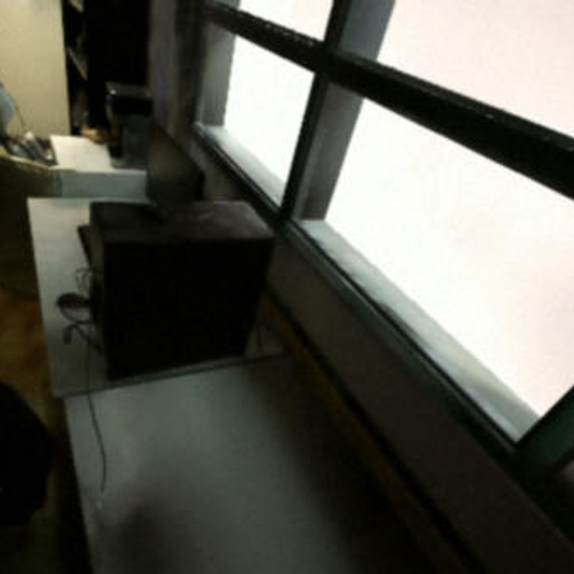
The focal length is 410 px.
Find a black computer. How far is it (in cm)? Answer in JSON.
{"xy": [173, 305], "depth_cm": 117.0}
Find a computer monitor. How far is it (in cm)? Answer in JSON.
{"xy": [171, 178], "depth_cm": 157.1}
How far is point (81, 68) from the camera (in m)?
2.376
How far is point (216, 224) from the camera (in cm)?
115.0
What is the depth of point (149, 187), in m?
1.826
